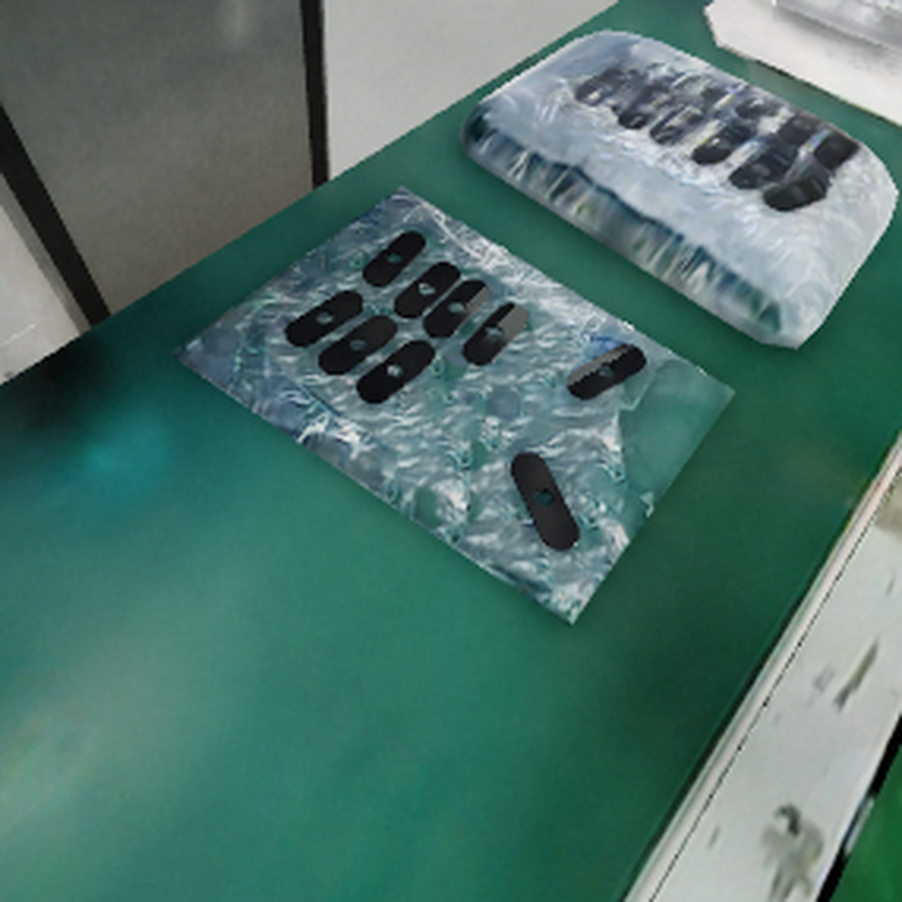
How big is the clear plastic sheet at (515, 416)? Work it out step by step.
Physical span: about 19.6 cm
Opposite edges: (293, 265), (652, 509)
Apparent span = sqrt((652 - 293)^2 + (509 - 265)^2) = 434 px
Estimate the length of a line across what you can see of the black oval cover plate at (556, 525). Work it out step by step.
Physical span: about 4.1 cm
Opposite edges: (520, 454), (567, 548)
Apparent span = sqrt((567 - 520)^2 + (548 - 454)^2) = 105 px
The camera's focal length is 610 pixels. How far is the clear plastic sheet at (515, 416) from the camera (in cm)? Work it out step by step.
Distance from the camera = focal length * physical span / apparent span = 610 * 19.6 / 434 = 27.5 cm
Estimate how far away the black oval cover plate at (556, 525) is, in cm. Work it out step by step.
Distance from the camera = focal length * physical span / apparent span = 610 * 4.1 / 105 = 23.8 cm
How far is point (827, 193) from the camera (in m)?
0.295
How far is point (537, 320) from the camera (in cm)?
28.8
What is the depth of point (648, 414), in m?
0.263
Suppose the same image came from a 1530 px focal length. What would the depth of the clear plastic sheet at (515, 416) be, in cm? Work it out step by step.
Distance from the camera = focal length * physical span / apparent span = 1530 * 19.6 / 434 = 69.1 cm
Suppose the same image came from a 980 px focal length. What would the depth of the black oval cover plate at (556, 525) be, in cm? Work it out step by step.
Distance from the camera = focal length * physical span / apparent span = 980 * 4.1 / 105 = 38.3 cm
